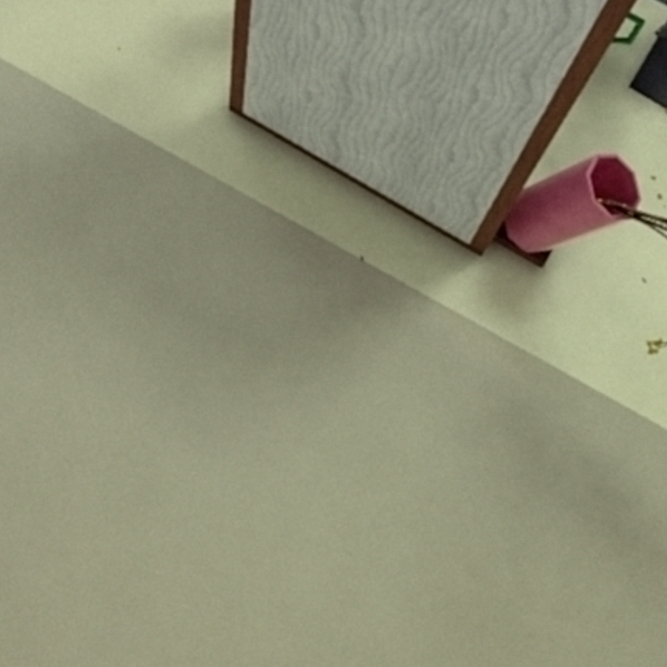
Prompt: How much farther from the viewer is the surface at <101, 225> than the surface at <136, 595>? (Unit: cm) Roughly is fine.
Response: Seen from the camera, the surface at <101, 225> lies further off than the surface at <136, 595> by about 8cm.

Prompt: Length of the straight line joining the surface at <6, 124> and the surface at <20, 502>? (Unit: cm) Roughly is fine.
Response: The real-world distance between the surface at <6, 124> and the surface at <20, 502> is approximately 26cm.

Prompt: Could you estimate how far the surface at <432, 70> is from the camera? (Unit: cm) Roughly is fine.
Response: The depth of the surface at <432, 70> is 51cm.

